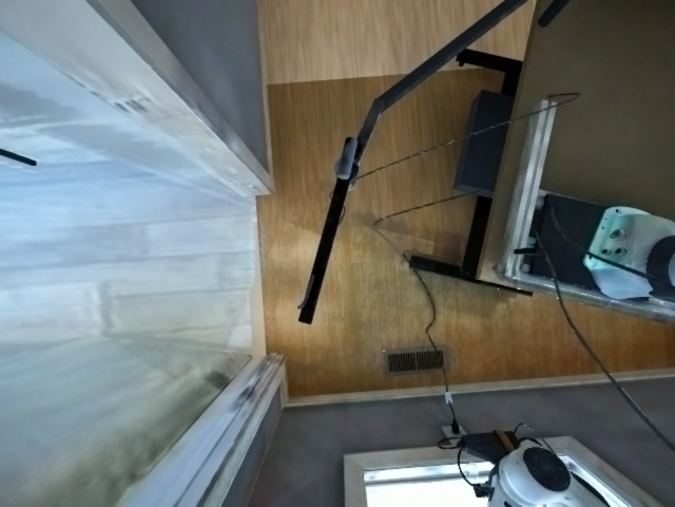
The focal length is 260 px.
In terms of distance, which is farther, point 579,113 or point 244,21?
point 244,21

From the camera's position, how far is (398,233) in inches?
55.03

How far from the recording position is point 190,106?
24.36 inches

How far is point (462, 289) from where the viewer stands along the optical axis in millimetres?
1387

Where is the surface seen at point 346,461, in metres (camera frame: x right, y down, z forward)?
(0.031, 0.717, 0.900)

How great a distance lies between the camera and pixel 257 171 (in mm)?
1103

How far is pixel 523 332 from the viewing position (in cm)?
137.9

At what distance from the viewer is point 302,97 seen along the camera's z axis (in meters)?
1.423

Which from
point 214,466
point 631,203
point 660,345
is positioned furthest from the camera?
point 660,345

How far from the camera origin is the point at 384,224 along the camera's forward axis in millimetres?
1400

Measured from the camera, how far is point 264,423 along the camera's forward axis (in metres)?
0.988

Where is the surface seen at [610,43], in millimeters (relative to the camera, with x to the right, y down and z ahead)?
(737, -566, 704)

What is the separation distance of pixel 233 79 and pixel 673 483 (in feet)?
6.124

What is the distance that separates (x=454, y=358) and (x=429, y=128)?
1.240m

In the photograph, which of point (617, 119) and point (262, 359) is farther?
point (262, 359)

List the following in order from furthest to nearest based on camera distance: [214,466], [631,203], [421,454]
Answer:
[421,454], [631,203], [214,466]

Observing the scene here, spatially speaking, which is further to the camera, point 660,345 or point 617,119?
point 660,345

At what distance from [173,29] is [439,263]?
4.175 ft

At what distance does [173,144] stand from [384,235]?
993 millimetres

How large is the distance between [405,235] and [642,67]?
92.5 centimetres

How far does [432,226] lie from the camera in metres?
1.398

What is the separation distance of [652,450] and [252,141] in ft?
6.006

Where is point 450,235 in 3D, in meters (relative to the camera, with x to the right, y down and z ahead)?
(0.608, -0.099, 1.397)
